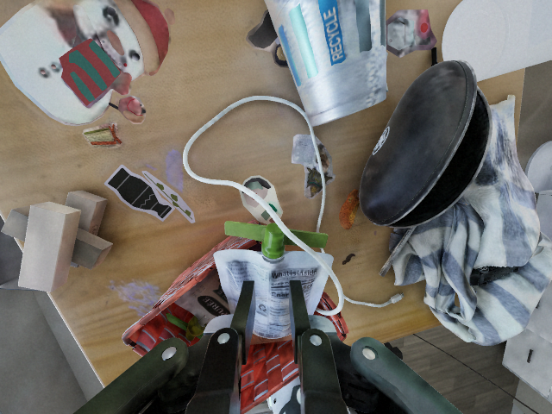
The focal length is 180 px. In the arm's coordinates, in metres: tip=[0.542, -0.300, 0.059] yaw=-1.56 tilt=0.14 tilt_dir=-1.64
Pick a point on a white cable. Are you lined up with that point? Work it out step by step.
White cable: at (339, 288)
Where the gripper would land: (270, 285)
Error right in the image ≈ 0.049 m
Error up in the image ≈ -0.004 m
Image right, in the arm's axes = (cos(yaw), sin(yaw)) = (cos(-1.56), sin(-1.56)) = (0.011, -1.000)
Image up, in the arm's axes = (-sin(yaw), cos(yaw)) = (1.000, 0.011)
Move = error right · image right + error up · image up = 0.049 · (0.011, -1.000) + (-0.004) · (1.000, 0.011) = (-0.003, -0.049) m
New position = tip + move = (0.542, -0.300) + (-0.003, -0.049) = (0.539, -0.349) m
Length of the move = √((-0.003)² + (-0.049)²) = 0.049 m
Lined up (within 0.02 m)? 0.049 ≥ 0.02, so no
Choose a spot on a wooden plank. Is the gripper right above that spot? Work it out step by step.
Wooden plank: at (84, 251)
Where the gripper would land: (270, 285)
Error right in the image ≈ -0.167 m
Error up in the image ≈ 0.004 m
Image right, in the arm's axes = (cos(yaw), sin(yaw)) = (cos(-1.56), sin(-1.56)) = (0.011, -1.000)
Image up, in the arm's axes = (-sin(yaw), cos(yaw)) = (1.000, 0.011)
Move = error right · image right + error up · image up = -0.167 · (0.011, -1.000) + 0.004 · (1.000, 0.011) = (0.002, 0.167) m
New position = tip + move = (0.542, -0.300) + (0.002, 0.167) = (0.544, -0.133) m
Length of the move = √(0.002² + 0.167²) = 0.167 m
Lined up (within 0.02 m)? 0.167 ≥ 0.02, so no
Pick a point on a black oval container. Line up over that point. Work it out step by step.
Black oval container: at (455, 125)
Where the gripper would land: (270, 285)
Error right in the image ≈ 0.143 m
Error up in the image ≈ 0.112 m
Image right, in the arm's axes = (cos(yaw), sin(yaw)) = (cos(-1.56), sin(-1.56)) = (0.011, -1.000)
Image up, in the arm's axes = (-sin(yaw), cos(yaw)) = (1.000, 0.011)
Move = error right · image right + error up · image up = 0.143 · (0.011, -1.000) + 0.112 · (1.000, 0.011) = (0.114, -0.142) m
New position = tip + move = (0.542, -0.300) + (0.114, -0.142) = (0.656, -0.442) m
Length of the move = √(0.114² + (-0.142)²) = 0.182 m
Already lined up (within 0.02 m)? 0.182 ≥ 0.02, so no
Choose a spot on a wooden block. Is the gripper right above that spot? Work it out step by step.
Wooden block: at (46, 260)
Where the gripper would land: (270, 285)
Error right in the image ≈ -0.184 m
Error up in the image ≈ 0.004 m
Image right, in the arm's axes = (cos(yaw), sin(yaw)) = (cos(-1.56), sin(-1.56)) = (0.011, -1.000)
Image up, in the arm's axes = (-sin(yaw), cos(yaw)) = (1.000, 0.011)
Move = error right · image right + error up · image up = -0.184 · (0.011, -1.000) + 0.004 · (1.000, 0.011) = (0.002, 0.184) m
New position = tip + move = (0.542, -0.300) + (0.002, 0.184) = (0.544, -0.116) m
Length of the move = √(0.002² + 0.184²) = 0.184 m
Lined up (within 0.02 m)? 0.184 ≥ 0.02, so no
